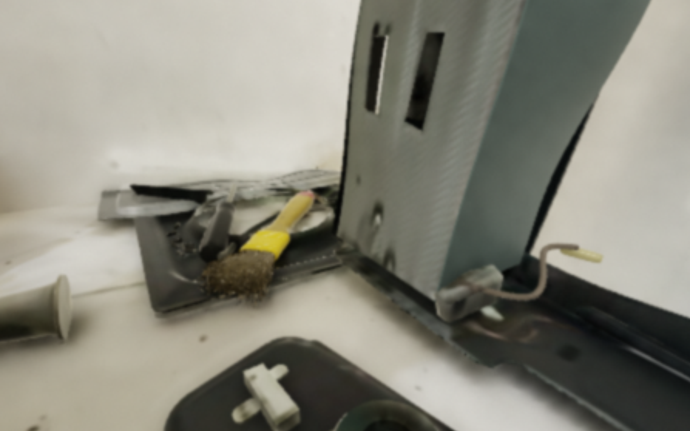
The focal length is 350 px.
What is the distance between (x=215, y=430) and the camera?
0.129 m

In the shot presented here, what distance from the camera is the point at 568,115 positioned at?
152mm

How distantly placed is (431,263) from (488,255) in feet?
0.115

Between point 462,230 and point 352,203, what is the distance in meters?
0.067

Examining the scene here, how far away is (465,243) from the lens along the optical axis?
0.150m

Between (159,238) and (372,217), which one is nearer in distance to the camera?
(372,217)

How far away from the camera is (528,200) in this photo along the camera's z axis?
17.2 cm

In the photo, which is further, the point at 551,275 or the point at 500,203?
the point at 551,275

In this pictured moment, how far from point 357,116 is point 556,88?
0.083m

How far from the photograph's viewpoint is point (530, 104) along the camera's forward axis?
0.132m

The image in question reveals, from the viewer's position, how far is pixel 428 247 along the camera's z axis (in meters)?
0.153

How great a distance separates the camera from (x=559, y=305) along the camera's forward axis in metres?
0.191

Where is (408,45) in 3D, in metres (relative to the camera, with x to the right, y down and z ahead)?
(0.025, -0.065, 0.144)

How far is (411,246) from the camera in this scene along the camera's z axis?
16.1cm

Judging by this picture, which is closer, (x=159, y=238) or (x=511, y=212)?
(x=511, y=212)

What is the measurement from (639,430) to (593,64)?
13.6 cm

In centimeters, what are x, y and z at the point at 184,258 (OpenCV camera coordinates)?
(-11.8, 3.3, 26.0)

